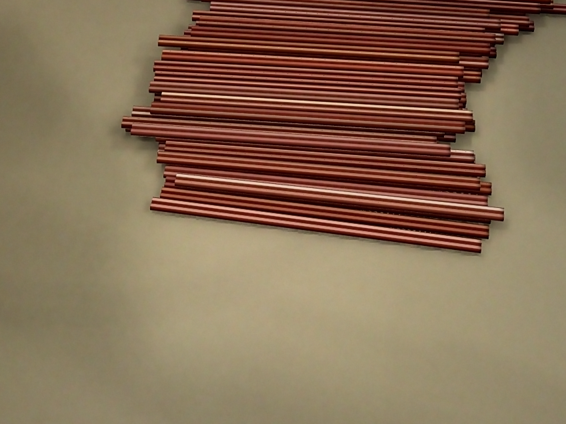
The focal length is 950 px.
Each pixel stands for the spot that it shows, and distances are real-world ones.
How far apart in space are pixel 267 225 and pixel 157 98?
0.252ft

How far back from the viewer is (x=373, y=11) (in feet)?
1.396

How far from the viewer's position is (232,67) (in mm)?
406

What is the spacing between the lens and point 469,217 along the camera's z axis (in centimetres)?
36.9

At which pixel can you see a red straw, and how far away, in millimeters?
[287,38], 412 millimeters

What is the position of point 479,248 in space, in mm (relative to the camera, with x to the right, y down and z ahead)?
(75, 14, 363)

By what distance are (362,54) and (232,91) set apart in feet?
0.192

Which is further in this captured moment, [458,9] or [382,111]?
[458,9]

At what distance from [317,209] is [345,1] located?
0.361 ft

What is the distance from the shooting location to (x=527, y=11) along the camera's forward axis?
42.5 centimetres

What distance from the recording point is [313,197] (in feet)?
1.223

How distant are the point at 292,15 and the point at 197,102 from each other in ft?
0.212

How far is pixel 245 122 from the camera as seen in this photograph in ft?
1.292

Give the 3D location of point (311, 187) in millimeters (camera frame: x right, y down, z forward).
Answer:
(11, -10, 375)

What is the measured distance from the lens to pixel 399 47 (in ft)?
1.343

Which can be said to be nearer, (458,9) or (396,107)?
(396,107)

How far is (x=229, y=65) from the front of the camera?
0.407 m

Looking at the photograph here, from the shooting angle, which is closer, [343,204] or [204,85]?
[343,204]
